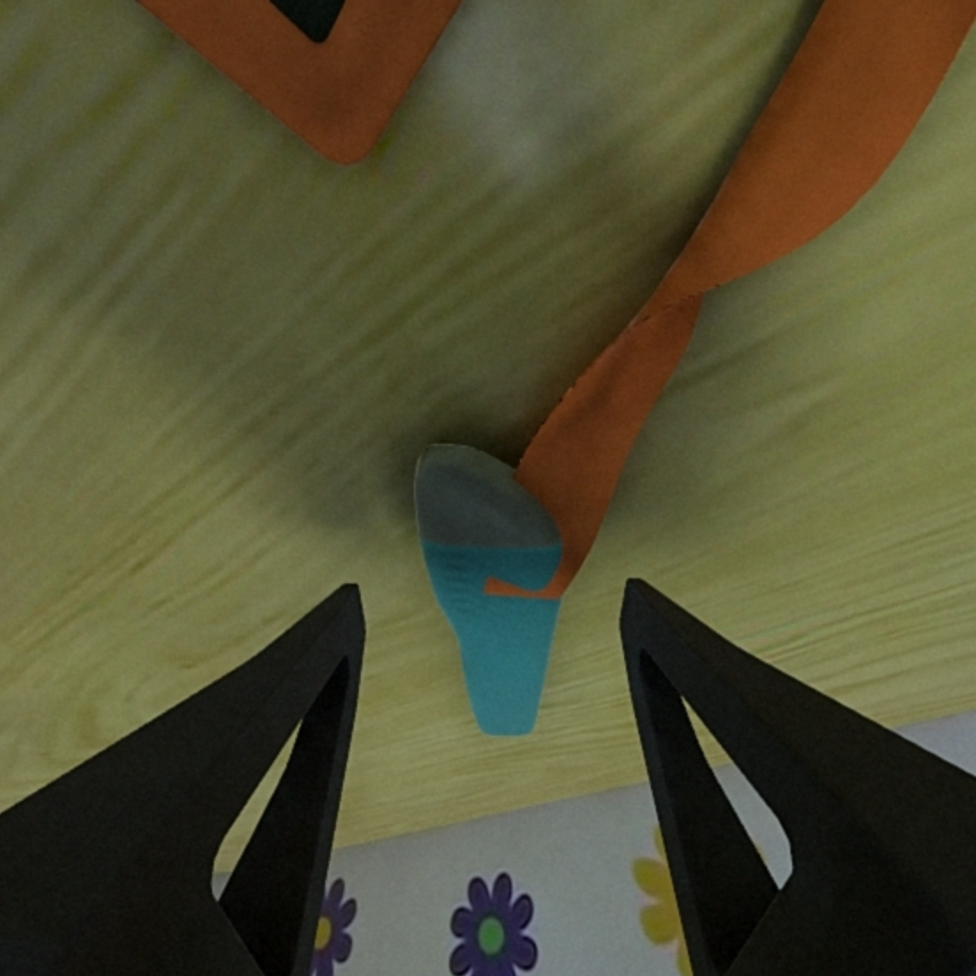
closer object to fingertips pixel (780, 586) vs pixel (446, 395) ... pixel (446, 395)
